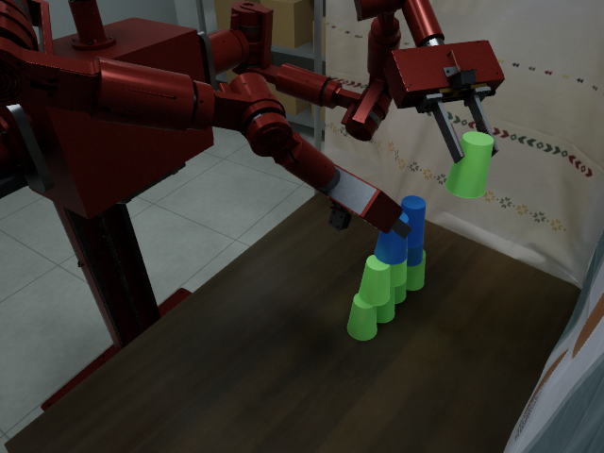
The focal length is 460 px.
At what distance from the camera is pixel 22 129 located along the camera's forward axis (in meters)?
0.615

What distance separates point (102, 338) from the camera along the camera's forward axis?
1.829 m

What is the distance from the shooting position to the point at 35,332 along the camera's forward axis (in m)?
1.857

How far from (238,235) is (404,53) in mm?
1755

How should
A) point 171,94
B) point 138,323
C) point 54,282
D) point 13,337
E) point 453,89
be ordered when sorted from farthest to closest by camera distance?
point 54,282, point 13,337, point 138,323, point 453,89, point 171,94

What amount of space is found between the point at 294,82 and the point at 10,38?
0.675 m

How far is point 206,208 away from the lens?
2.530 meters

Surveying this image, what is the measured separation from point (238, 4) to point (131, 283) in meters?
0.776

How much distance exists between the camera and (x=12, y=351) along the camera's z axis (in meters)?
1.785

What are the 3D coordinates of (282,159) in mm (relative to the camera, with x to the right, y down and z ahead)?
(-23, -80, 546)

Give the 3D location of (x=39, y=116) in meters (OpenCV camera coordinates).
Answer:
(-0.373, -0.156, 0.647)

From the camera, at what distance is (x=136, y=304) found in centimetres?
131.2

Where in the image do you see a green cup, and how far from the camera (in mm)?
(466, 186), 663 mm

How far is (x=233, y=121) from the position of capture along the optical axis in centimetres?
52.3

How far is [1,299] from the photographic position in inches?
78.99

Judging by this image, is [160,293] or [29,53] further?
[160,293]

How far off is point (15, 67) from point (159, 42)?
396 millimetres

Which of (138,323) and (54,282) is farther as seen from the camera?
(54,282)
